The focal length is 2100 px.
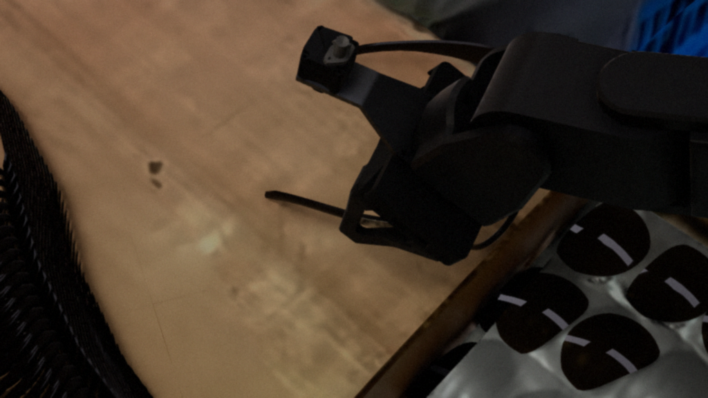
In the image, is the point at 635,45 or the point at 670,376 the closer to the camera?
the point at 670,376

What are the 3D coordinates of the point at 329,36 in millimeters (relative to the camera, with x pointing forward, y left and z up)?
(1132, 13, 87)

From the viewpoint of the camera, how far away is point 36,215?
1.238m

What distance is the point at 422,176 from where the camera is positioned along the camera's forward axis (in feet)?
3.668

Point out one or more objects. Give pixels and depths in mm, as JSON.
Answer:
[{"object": "brown lens", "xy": [686, 291], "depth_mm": 1237}]

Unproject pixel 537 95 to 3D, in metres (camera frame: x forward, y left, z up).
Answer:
(1.064, -0.093, 0.052)

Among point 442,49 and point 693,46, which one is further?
point 693,46

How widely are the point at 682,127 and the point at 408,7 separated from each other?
0.378 m

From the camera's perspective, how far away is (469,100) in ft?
3.671

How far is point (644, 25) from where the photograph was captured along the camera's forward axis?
151.5cm

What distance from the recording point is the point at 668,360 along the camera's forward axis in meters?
1.216

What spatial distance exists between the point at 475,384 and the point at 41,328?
24.9 cm

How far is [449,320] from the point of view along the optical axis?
3.971 feet

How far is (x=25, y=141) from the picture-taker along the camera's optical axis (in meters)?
1.283

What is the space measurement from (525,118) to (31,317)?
0.316 meters

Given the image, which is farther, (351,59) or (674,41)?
(674,41)

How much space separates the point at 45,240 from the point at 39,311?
56mm

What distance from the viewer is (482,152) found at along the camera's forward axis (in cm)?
108.0
